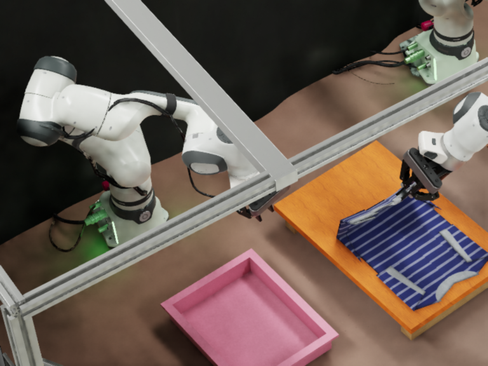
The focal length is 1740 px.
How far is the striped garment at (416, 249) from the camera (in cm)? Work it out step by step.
Actual span: about 28.8 cm
Opposite edges: (371, 206), (453, 285)
Apparent span = sqrt((453 - 371)^2 + (285 - 206)^2) = 114 px
Distance from the camera = focal length * actual span / apparent span = 1740 * 28.8 / 114 = 439.6 cm
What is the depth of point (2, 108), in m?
4.436
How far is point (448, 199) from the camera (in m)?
4.708
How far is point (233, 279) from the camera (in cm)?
455.1
